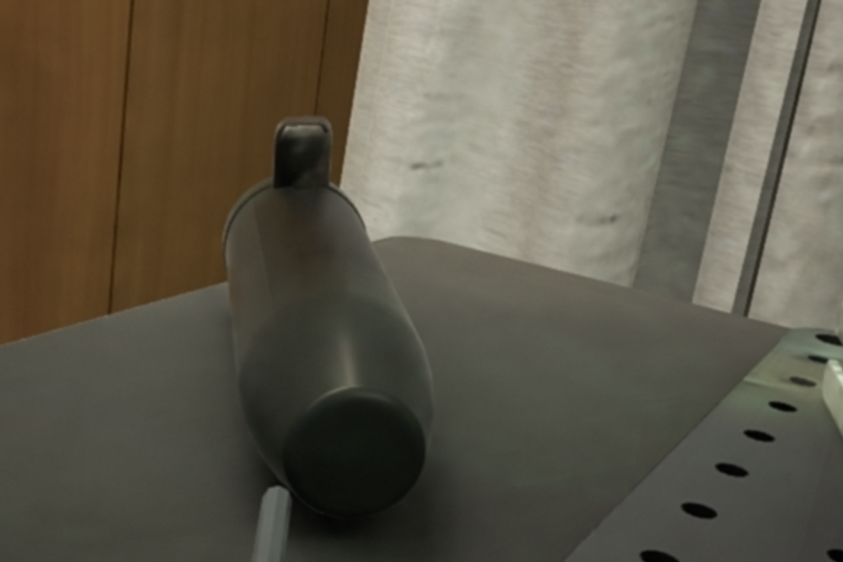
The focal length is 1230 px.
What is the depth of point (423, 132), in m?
0.830
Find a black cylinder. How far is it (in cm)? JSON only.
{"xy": [363, 368], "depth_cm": 21.5}
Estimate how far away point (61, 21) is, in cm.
140.6
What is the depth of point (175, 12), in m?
1.499
